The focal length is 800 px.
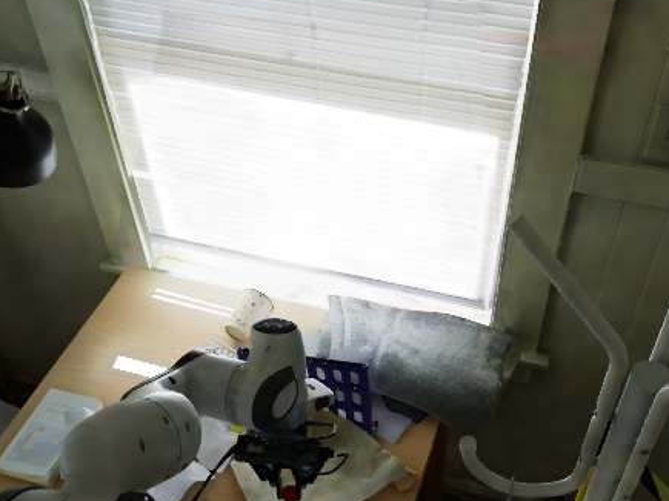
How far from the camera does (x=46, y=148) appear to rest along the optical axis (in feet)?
5.403

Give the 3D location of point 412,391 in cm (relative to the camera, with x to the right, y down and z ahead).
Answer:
(17.0, 30.8, 170.0)

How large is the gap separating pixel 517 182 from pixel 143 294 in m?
0.987

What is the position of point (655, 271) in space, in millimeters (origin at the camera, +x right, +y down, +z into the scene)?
(661, 48, 1630)

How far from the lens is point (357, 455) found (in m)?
1.598

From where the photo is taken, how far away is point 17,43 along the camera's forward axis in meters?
1.830

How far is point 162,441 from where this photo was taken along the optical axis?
35.71 inches

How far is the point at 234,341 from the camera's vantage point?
6.265ft

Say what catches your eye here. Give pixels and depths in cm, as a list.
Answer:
- grey rolled towel (426, 364): 172.6 cm
- white coat stand (640, 426): 72.0 cm

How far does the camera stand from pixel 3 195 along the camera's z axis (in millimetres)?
2195

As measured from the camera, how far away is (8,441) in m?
1.720

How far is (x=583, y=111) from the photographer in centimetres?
144.6
